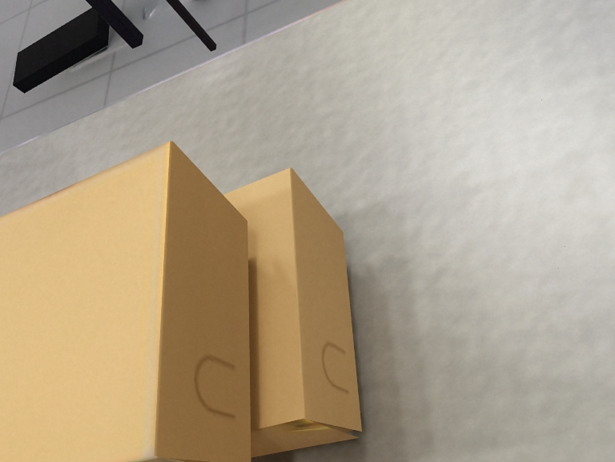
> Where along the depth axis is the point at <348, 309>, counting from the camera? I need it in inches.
approx. 11.0 in
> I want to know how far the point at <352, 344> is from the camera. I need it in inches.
approx. 10.7 in
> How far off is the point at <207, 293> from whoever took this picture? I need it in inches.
approx. 8.4 in
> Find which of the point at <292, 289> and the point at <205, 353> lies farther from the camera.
the point at <292, 289>
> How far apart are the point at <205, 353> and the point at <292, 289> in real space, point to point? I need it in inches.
approx. 1.9 in
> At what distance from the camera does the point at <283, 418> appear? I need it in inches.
approx. 8.9 in
